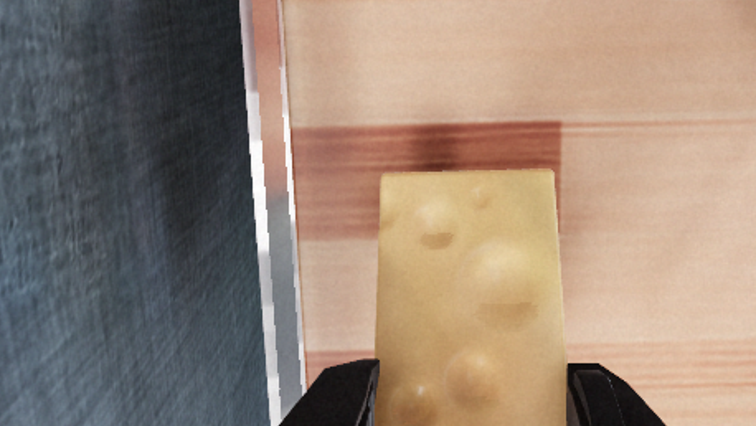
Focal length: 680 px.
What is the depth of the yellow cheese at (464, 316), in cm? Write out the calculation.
Actual span ≈ 3.8 cm
Opposite edges: (376, 316), (564, 316)
Span in the image = 564 − 376 = 188 px
Depth = focal length × actual span ÷ span in the image = 680 × 3.8 ÷ 188 = 13.7 cm
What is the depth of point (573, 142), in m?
0.172
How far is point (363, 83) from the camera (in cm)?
16.9
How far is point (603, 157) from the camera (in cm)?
17.3
